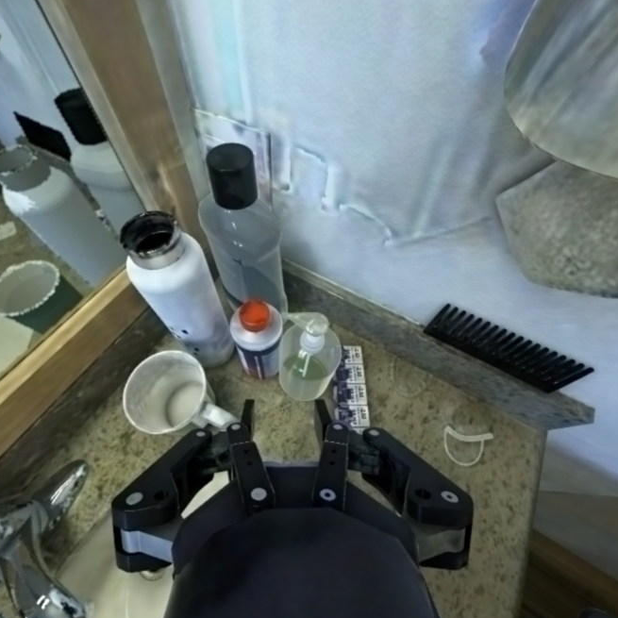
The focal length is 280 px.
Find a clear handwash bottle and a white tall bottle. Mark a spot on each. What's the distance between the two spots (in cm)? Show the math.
Clear handwash bottle: at (299, 379), depth: about 31.9 cm
White tall bottle: at (185, 275), depth: about 25.2 cm
Gap across the image: about 15.3 cm
Depth gap = 31.9 - 25.2 = 6.7 cm
Distance = sqrt(gap across the image^2 + depth gap^2) = sqrt(15.3^2 + 6.7^2) = 16.7 cm
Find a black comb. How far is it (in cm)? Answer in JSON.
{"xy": [466, 346], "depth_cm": 35.2}
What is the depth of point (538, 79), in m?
0.111
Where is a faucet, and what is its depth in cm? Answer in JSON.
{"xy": [34, 523], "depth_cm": 31.2}
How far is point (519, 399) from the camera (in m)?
0.357
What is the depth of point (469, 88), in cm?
18.5
